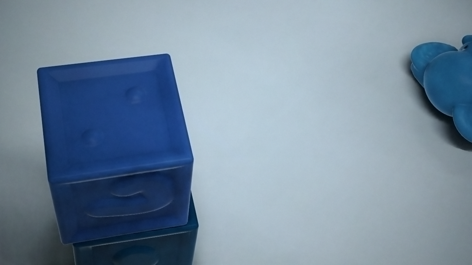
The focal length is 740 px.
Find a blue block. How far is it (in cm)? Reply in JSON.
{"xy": [93, 113], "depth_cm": 28.4}
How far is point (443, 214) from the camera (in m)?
0.397
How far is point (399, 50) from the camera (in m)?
0.460
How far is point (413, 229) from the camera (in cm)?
39.0
